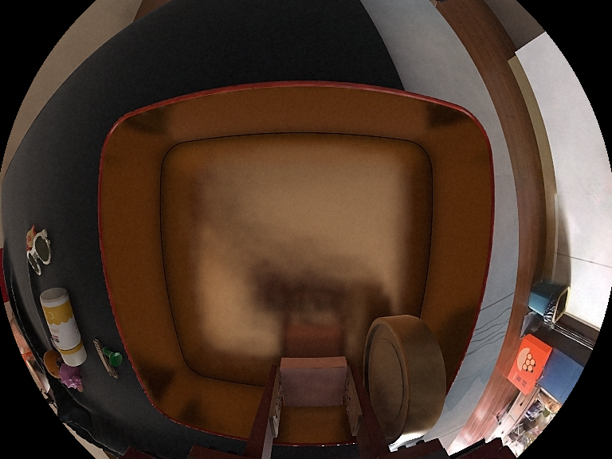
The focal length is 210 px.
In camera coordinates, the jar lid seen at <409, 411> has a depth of 5.4 centimeters.
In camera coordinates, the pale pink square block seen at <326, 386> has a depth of 10.3 centimeters.
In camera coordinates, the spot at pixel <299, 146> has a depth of 11.3 centimeters.
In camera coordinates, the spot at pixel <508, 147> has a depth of 77.9 centimeters.
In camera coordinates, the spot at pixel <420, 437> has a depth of 14.7 centimeters.
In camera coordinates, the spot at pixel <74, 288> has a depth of 13.1 centimeters.
